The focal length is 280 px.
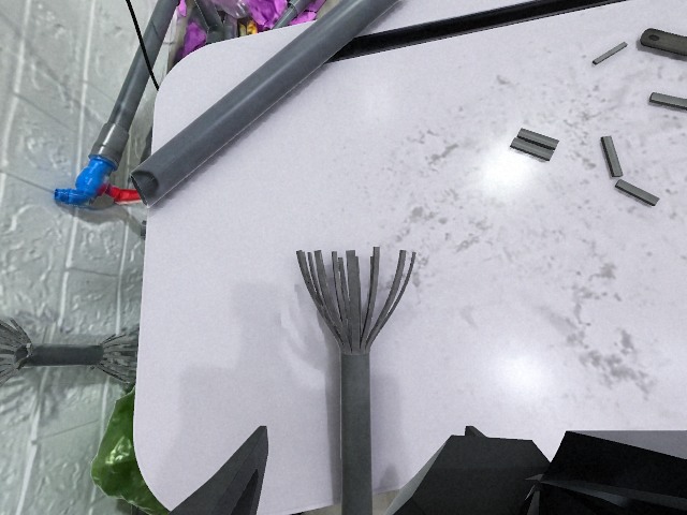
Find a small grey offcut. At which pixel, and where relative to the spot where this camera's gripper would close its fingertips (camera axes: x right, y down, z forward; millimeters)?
[636, 193], offset (188, -121, 66)

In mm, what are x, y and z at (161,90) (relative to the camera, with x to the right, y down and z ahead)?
(-175, -161, 265)

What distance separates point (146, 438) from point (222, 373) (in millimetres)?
67

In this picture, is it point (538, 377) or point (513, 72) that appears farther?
point (513, 72)

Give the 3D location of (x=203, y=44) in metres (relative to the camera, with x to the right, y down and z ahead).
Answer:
(-0.321, -0.488, 0.632)

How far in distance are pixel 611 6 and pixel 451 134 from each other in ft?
0.564

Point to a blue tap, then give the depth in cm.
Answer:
[91,184], 36.8 cm

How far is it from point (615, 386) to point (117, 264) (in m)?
0.585

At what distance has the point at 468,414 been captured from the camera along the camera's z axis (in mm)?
171

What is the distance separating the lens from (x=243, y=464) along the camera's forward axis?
0.303 feet

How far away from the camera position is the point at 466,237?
0.644ft

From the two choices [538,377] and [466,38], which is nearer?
[538,377]

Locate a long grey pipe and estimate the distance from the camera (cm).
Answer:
[229,121], 22.1 cm

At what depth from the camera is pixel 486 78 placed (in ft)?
0.735

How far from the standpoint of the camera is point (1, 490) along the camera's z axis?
28.9cm

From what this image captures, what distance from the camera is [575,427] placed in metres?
0.163

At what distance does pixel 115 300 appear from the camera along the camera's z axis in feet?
1.384

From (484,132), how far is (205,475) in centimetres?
31.5

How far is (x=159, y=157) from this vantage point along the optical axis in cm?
21.3

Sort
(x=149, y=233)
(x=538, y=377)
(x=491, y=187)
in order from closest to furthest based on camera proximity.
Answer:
(x=538, y=377)
(x=491, y=187)
(x=149, y=233)
